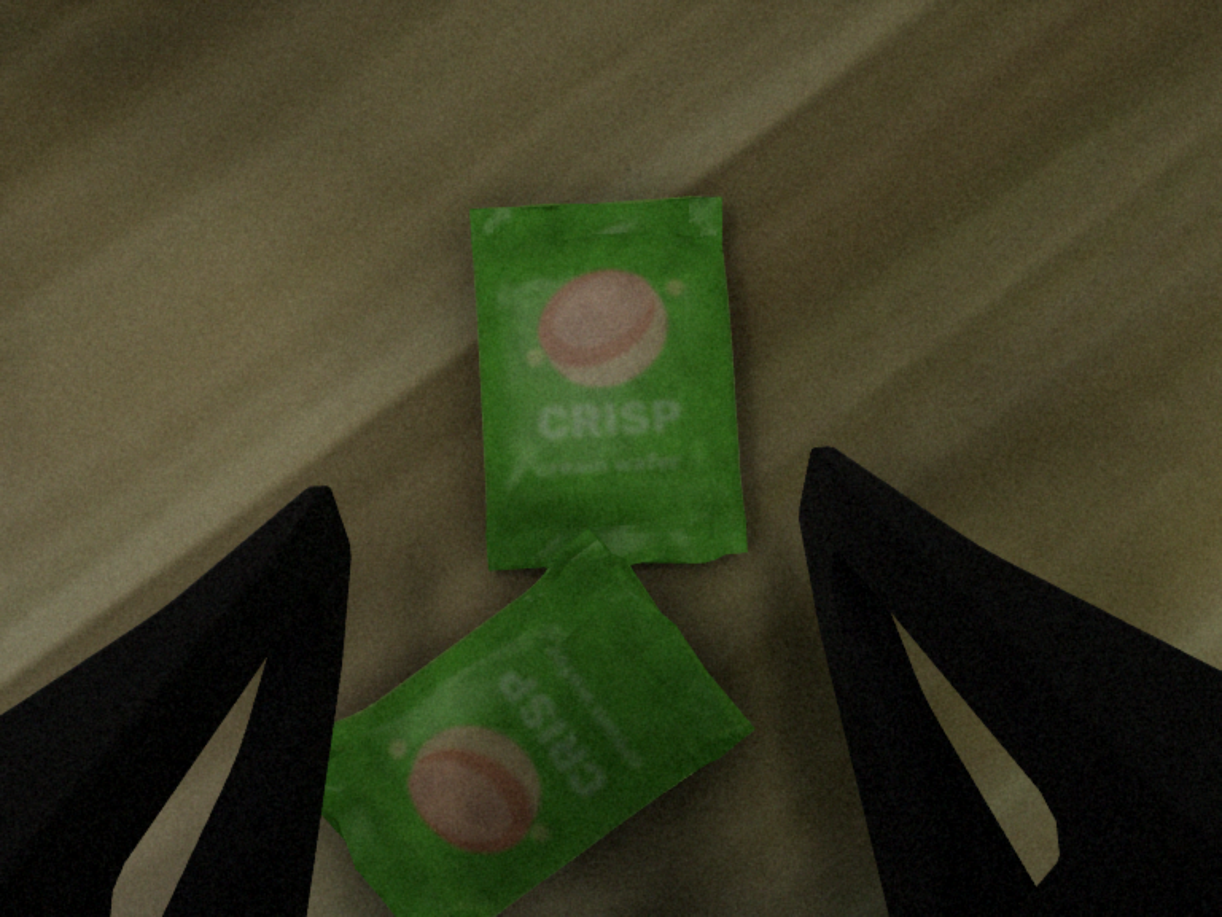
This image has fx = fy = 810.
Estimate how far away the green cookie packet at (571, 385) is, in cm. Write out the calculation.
Physical size ≈ 4.9 cm
Edges: (480, 391), (734, 377)
Size in the image = √((734 − 480)² + (391 − 377)²) = 254 px
Depth = focal length × physical size / size in the image = 810 × 4.9 / 254 = 15.6 cm
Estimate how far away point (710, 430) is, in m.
0.154
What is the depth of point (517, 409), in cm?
15.3
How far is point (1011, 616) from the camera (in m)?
0.069
